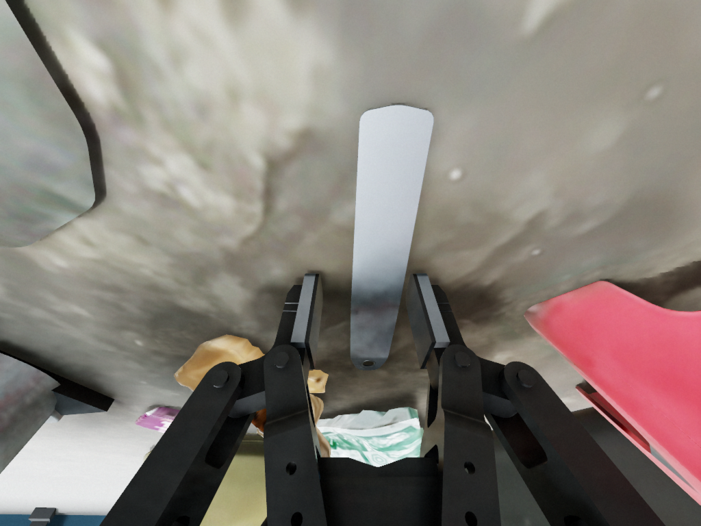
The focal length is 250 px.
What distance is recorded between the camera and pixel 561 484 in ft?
0.218

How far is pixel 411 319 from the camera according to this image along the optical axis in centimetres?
11.9

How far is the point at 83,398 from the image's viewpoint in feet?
0.656

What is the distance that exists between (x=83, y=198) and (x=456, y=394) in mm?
139

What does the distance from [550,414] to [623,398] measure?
3.03 inches

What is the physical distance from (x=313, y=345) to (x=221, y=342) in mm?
77

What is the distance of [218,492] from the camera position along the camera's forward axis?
28.5 centimetres

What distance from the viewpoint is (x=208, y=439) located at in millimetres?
69

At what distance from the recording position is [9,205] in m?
0.085

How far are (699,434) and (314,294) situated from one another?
0.159m

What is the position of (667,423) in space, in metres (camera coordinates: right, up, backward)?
(0.129, -0.065, -0.101)

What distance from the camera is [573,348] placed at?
0.124 m

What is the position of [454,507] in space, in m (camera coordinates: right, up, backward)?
(0.023, -0.053, -0.055)

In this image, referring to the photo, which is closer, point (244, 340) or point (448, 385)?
point (448, 385)

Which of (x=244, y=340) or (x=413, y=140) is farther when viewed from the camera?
(x=244, y=340)

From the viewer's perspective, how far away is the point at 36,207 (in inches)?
3.38

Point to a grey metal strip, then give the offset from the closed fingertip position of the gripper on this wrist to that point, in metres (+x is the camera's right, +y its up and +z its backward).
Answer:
(387, 203), offset (0.006, 0.036, 0.031)

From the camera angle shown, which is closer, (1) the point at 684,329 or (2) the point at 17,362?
(1) the point at 684,329
